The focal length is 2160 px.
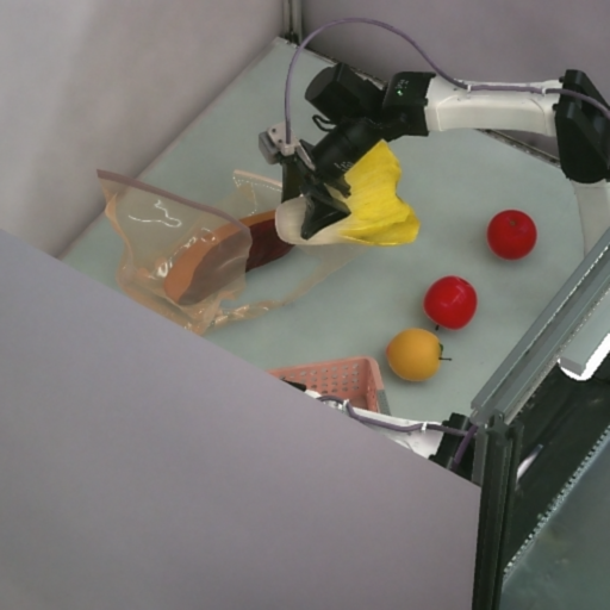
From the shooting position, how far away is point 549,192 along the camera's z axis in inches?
131.93

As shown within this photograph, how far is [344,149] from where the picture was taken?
9.663 ft

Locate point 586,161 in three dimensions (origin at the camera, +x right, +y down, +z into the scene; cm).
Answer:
(37.1, -18.9, 284.6)

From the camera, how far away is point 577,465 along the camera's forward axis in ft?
9.884

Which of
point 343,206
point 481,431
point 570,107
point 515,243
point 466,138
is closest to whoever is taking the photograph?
point 481,431

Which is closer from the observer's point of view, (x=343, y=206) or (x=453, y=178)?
(x=343, y=206)

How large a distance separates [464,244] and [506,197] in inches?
4.75

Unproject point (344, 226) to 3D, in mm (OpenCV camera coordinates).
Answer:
(56, -109, 3029)

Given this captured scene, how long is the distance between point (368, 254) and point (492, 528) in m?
1.394

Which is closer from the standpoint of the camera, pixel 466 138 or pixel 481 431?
pixel 481 431

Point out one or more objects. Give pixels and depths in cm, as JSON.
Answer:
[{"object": "translucent plastic bag", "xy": [191, 268], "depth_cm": 293.9}, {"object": "red fake apple", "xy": [517, 236], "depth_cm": 321.0}, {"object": "orange fake fruit", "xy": [418, 365], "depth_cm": 306.5}, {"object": "red fake fruit", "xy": [448, 310], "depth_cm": 312.1}]

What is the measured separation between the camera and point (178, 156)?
134.39 inches

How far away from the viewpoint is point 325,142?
116.44 inches

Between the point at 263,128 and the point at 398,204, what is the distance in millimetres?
473

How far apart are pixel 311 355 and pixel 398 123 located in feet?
1.424

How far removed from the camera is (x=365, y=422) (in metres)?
2.503

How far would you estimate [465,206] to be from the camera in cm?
333.4

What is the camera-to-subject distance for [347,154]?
2.948m
